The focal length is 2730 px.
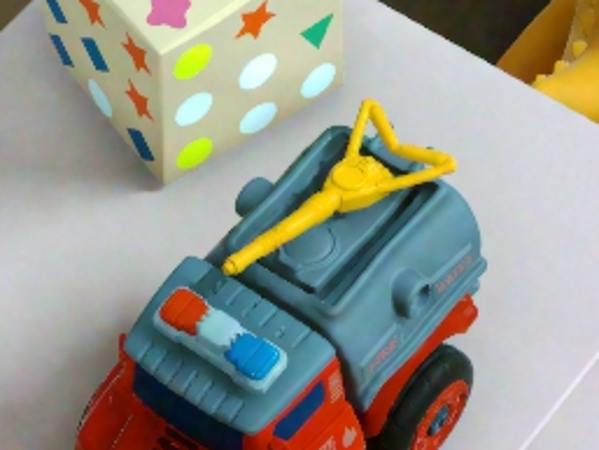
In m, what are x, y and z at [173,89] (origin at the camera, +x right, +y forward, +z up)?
(-0.030, 0.659, 0.033)

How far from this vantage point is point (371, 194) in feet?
1.962

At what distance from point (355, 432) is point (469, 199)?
0.330 ft

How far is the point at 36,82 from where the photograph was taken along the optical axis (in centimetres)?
71.2

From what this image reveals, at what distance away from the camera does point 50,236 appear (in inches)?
26.93

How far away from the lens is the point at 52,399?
0.657 meters

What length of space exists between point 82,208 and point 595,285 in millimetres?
130

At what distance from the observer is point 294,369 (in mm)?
581

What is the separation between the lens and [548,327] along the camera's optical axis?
66.5 centimetres

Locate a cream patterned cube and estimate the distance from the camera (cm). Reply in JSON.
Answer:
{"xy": [168, 54], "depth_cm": 64.7}

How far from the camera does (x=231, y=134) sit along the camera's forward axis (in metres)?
0.690

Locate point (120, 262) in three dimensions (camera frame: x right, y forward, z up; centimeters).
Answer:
(-4.5, 67.9, -0.9)

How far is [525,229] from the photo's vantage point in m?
0.681
